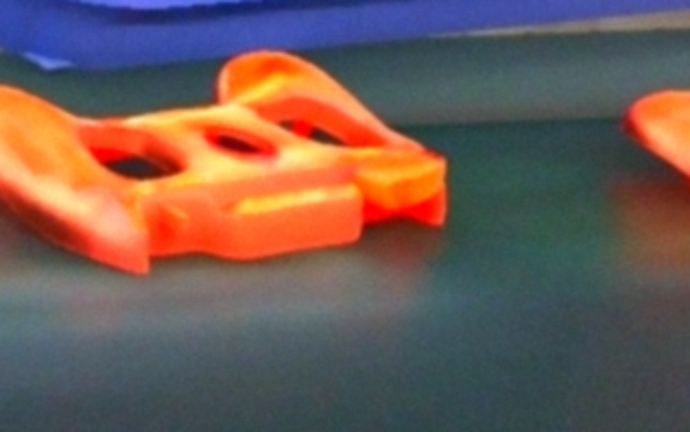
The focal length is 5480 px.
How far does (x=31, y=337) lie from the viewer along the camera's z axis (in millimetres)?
1356

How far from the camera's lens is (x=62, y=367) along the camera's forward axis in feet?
4.41

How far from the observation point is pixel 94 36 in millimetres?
1554

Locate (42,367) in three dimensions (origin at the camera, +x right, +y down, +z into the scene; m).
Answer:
(-0.074, 0.037, 1.340)

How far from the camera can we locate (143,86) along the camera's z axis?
5.127 ft

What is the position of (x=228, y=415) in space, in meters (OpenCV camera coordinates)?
(-0.029, 0.049, 1.339)

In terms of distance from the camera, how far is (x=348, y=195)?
4.811ft

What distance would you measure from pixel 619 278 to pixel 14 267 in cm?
18.8

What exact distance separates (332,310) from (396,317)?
0.70 inches

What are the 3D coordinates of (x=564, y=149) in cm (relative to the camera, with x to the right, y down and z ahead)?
(6.4, -1.9, 158.8)

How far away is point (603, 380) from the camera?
4.667ft

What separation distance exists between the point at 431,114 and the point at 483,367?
0.662 feet

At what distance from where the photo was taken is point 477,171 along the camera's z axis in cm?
155.2

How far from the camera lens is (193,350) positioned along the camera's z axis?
1374 millimetres

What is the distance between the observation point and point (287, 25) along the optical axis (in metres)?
1.61
